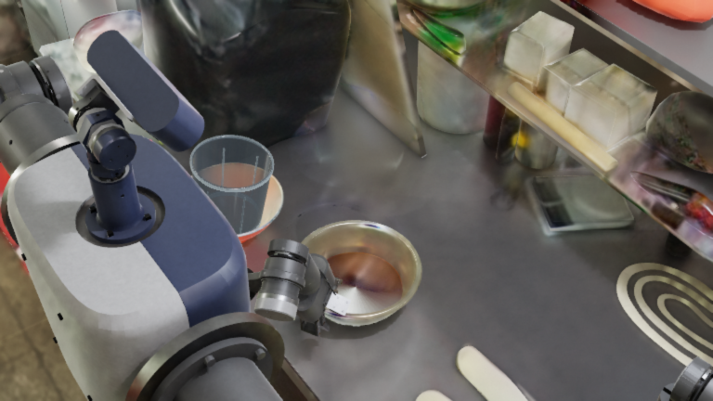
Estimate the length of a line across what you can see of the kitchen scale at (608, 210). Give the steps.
Real size ≈ 17.4 cm
Edges: (539, 203), (626, 202)
Size in the image = sqrt((626 - 539)^2 + (203 - 202)^2) = 87 px
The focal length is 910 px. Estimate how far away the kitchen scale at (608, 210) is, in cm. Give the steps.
Depth = focal length * real size / size in the image = 910 * 17.4 / 87 = 182.0 cm
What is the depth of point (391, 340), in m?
1.613
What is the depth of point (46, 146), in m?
1.046
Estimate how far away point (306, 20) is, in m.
1.739
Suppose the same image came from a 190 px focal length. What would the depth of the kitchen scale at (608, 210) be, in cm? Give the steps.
Depth = focal length * real size / size in the image = 190 * 17.4 / 87 = 38.0 cm
